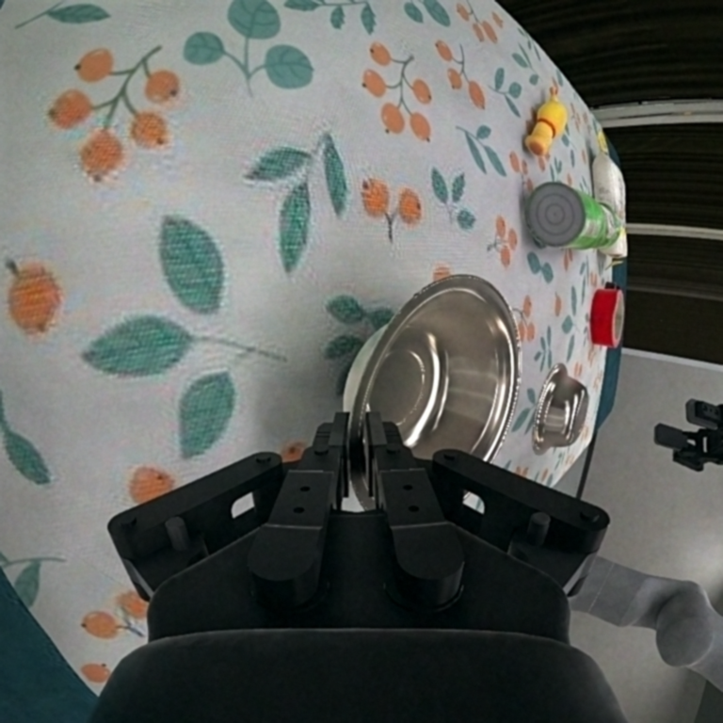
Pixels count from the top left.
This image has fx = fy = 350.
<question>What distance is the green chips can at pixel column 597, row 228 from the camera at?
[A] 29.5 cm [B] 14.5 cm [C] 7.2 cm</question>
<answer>A</answer>
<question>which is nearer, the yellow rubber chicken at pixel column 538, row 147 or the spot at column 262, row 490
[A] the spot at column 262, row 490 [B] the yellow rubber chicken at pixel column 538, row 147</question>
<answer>A</answer>
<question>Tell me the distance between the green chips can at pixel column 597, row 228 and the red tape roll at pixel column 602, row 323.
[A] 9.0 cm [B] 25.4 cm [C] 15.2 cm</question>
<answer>B</answer>
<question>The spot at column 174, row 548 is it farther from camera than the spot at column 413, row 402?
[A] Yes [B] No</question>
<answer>B</answer>
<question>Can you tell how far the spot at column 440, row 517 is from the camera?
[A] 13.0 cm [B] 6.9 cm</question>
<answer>B</answer>
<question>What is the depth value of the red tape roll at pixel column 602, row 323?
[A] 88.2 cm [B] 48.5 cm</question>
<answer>B</answer>
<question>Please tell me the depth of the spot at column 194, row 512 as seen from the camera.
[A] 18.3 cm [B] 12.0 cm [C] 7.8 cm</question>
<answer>C</answer>
